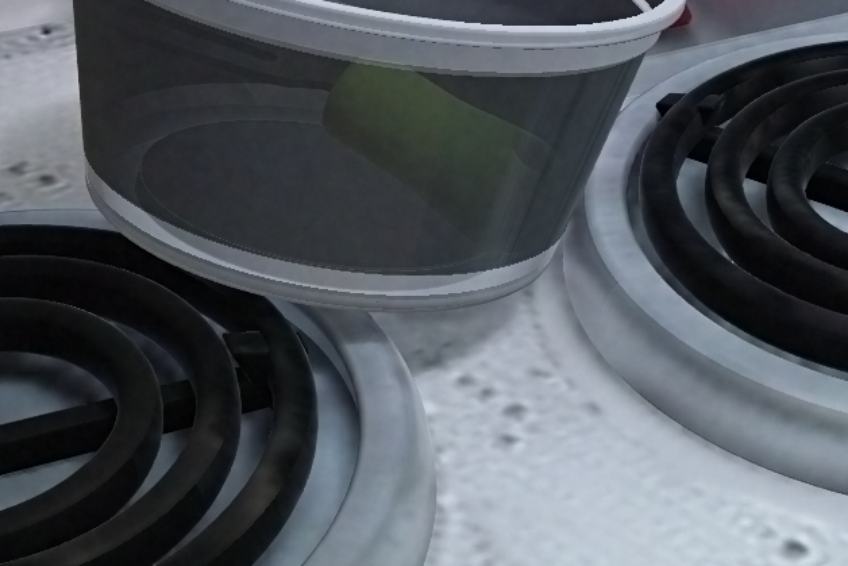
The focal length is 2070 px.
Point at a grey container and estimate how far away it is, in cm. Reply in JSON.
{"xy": [228, 100], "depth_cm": 31.0}
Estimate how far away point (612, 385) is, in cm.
34.0
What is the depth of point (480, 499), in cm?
31.6
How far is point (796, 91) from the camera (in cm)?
38.7
